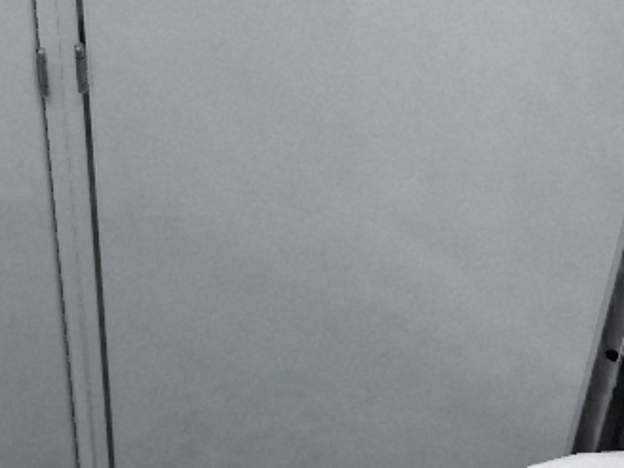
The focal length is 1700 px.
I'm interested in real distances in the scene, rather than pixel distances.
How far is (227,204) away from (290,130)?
6.52 inches

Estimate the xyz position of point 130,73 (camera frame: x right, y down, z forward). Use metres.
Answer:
(-0.192, -0.170, 1.807)

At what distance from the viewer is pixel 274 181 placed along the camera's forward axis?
5.860 feet

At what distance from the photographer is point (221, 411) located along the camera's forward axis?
2117mm

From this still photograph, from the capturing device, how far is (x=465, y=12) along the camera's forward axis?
150.0 centimetres

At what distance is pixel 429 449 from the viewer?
192.6 cm

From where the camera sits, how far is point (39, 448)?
230.5cm

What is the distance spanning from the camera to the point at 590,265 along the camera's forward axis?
1605 millimetres

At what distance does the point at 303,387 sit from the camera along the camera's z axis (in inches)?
78.23

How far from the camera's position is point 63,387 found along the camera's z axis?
2221 millimetres

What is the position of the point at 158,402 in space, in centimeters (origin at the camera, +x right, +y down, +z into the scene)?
(-19.7, 21.7, 218.6)

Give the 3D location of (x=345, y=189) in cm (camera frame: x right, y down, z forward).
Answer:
(3.4, -4.5, 173.2)

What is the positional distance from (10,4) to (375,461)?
2.218 ft

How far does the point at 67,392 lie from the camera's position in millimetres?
2231
